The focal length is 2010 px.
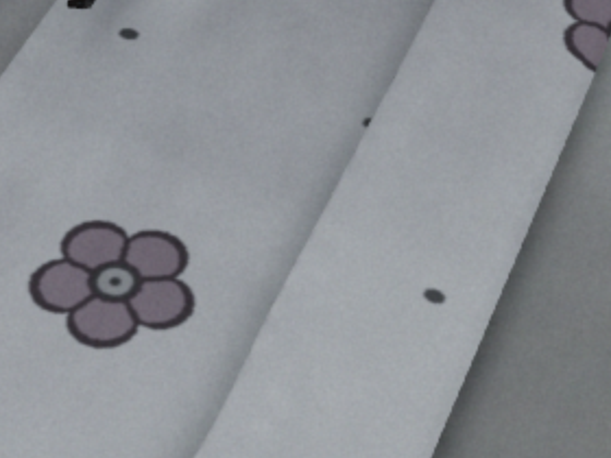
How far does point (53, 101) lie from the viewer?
547mm

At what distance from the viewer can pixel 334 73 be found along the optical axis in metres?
0.560

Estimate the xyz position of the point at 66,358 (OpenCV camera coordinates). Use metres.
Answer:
(-0.058, 0.031, 0.488)

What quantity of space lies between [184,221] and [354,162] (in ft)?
0.155

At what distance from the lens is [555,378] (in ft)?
1.627

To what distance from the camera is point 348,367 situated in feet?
1.588

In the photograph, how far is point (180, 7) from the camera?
57.5 centimetres

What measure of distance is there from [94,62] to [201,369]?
0.112 meters

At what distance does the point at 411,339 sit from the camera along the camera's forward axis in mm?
493

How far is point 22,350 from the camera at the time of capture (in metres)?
0.489

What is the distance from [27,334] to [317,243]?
7.6cm

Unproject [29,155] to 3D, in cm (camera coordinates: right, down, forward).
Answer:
(-7.3, -1.9, 53.2)

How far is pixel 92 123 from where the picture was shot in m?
0.542

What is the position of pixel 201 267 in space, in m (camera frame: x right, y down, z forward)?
(-0.026, 0.010, 0.510)

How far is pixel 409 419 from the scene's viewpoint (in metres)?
0.477
